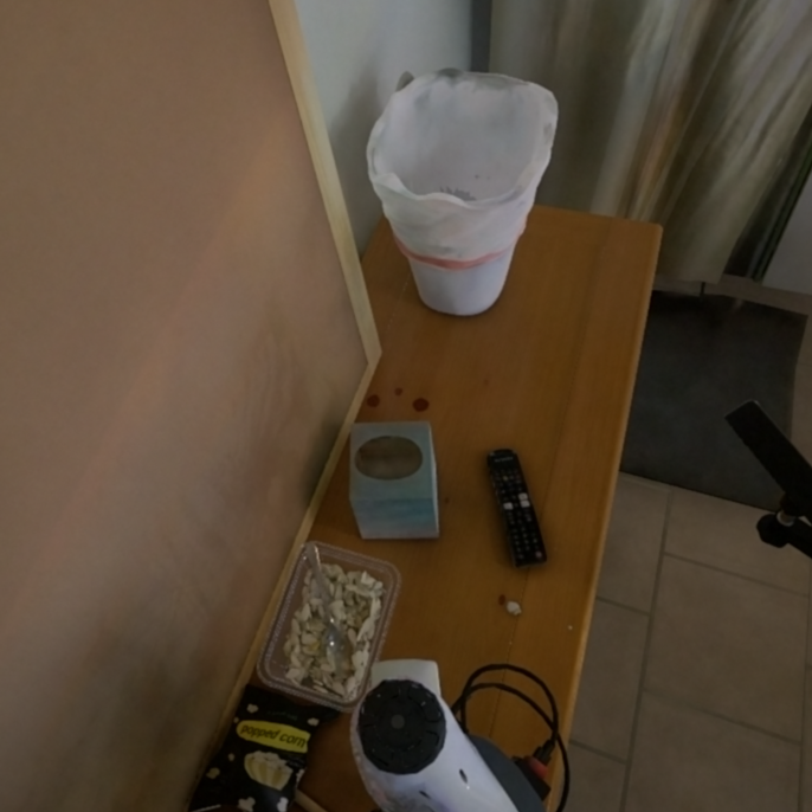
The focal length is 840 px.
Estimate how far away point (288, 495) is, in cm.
111.3
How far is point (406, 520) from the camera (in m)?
1.137
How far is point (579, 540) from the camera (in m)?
1.147
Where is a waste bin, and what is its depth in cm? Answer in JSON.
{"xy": [455, 187], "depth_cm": 145.3}
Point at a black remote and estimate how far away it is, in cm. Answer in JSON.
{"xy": [507, 483], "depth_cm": 118.7}
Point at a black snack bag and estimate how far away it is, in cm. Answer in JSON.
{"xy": [256, 769], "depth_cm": 97.9}
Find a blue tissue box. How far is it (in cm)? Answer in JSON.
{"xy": [390, 483], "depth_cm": 110.2}
